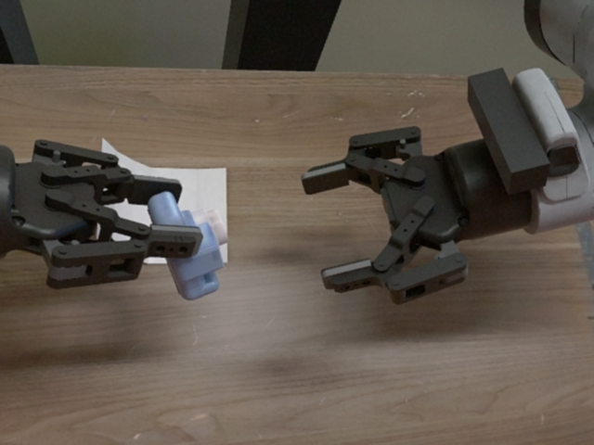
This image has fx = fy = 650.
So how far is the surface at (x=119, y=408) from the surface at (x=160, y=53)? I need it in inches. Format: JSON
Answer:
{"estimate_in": 51.3}
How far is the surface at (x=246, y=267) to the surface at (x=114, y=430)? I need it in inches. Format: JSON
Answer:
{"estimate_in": 7.5}
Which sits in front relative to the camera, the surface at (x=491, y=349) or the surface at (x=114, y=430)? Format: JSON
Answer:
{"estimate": "surface at (x=114, y=430)"}
